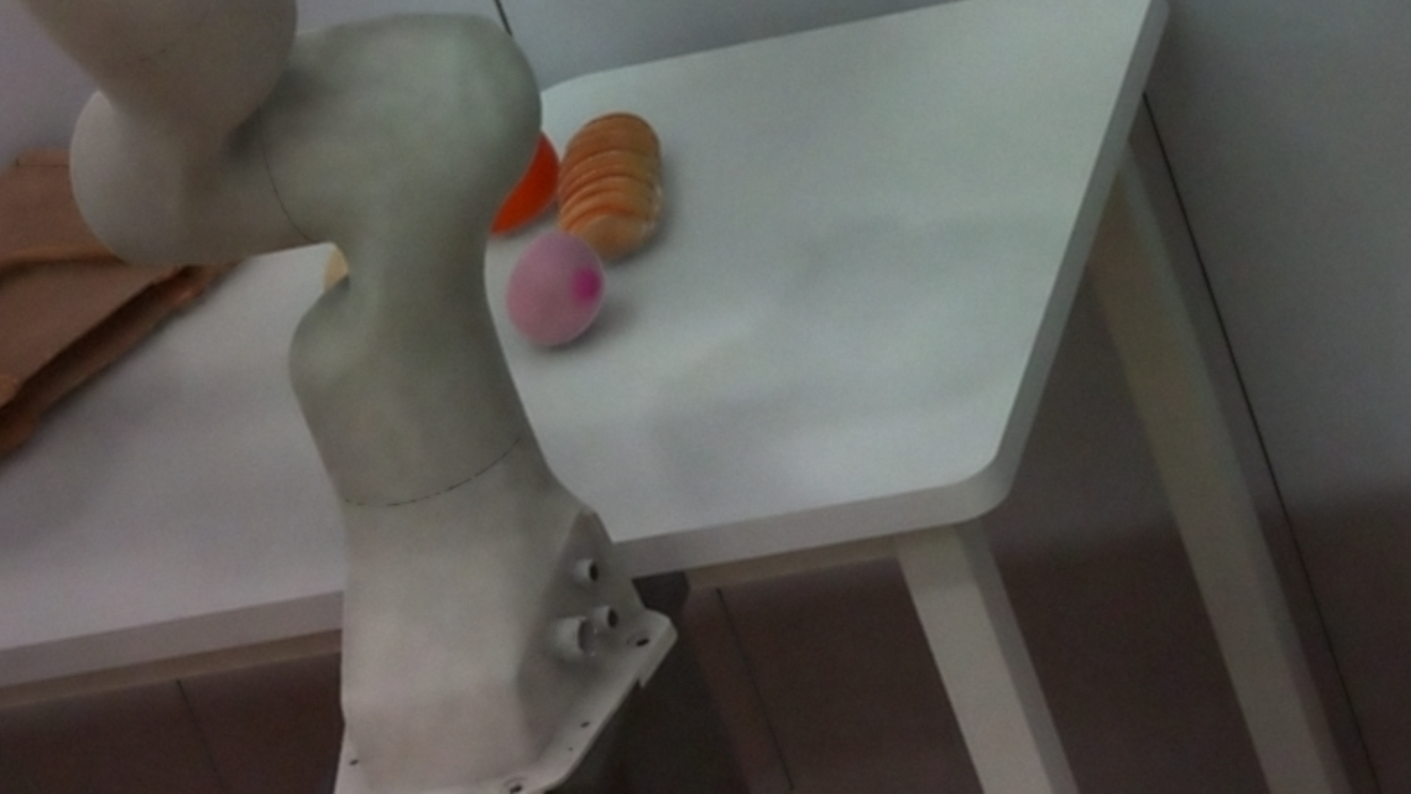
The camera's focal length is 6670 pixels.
### How wide does the hand have to open to take the pink peach near (x=547, y=275), in meters? Leave out the unit.
0.06

### Camera distance of the pink peach near (x=547, y=275), in meters? Leave out the unit.
3.92

### What is the depth value of the orange ridged bread near (x=607, y=155), in meters? Leave out the unit.
4.06

